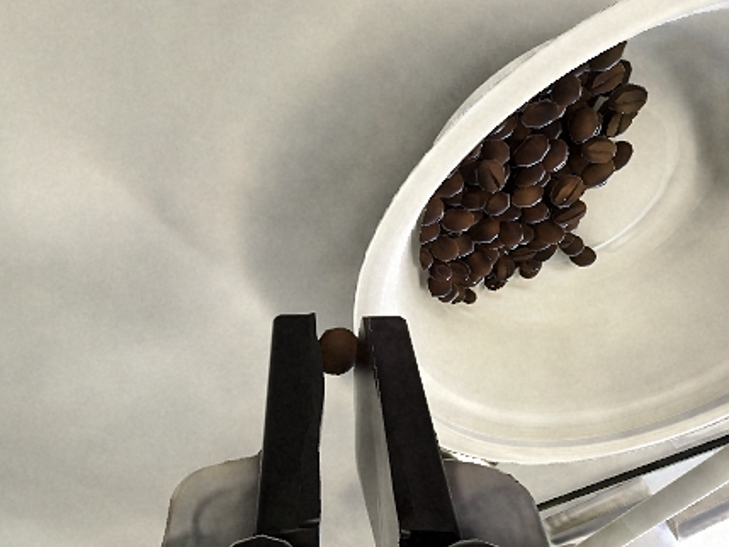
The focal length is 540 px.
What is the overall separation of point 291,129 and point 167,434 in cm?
16.3

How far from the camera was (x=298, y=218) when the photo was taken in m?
0.180

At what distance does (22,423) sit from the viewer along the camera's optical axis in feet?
0.734

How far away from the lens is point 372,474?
0.081 metres

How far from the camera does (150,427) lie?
0.239 meters

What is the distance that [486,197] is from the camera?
164 mm

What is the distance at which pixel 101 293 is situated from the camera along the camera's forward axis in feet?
0.607

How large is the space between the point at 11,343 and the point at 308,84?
0.151m

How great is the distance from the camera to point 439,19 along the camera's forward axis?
0.147 meters

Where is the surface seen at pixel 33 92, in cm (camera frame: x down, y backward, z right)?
(-5.0, -13.7, -9.3)

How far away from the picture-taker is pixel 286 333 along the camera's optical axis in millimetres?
85

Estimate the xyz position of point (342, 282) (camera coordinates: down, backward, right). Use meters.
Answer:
(0.003, -0.202, -0.012)

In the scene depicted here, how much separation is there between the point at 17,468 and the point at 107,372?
0.089 metres

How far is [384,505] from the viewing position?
73mm

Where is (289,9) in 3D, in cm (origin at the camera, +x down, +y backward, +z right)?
(-6.8, -13.7, -2.2)
